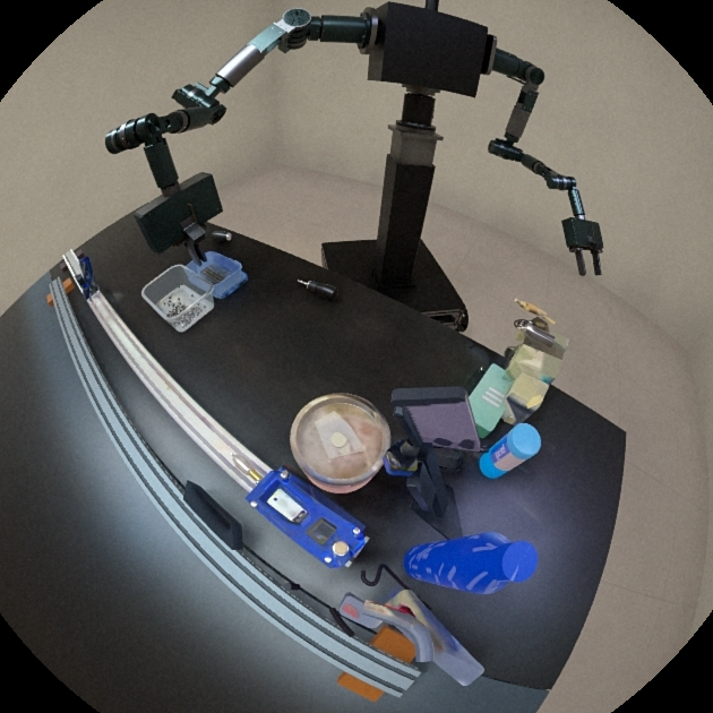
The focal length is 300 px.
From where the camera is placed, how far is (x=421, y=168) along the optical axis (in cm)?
85.1

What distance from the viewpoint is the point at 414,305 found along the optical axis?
47.49 inches

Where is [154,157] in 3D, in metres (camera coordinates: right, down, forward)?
(-0.312, -0.308, 0.321)

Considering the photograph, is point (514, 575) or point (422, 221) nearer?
point (514, 575)

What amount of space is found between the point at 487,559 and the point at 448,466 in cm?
23.4

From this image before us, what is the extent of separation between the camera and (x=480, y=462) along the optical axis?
365mm

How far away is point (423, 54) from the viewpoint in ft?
1.731

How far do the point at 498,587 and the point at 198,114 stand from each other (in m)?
0.815

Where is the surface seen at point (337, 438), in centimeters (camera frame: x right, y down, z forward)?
(-1.7, 7.3, 26.2)

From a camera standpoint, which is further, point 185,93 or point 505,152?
point 505,152

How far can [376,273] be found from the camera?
4.239 ft

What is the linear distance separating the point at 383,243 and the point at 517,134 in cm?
70.1

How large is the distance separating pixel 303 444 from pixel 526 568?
204 mm

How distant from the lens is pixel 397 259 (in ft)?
3.792

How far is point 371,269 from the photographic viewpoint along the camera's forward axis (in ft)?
4.307

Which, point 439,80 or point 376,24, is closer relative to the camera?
point 376,24

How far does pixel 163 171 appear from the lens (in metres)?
0.346
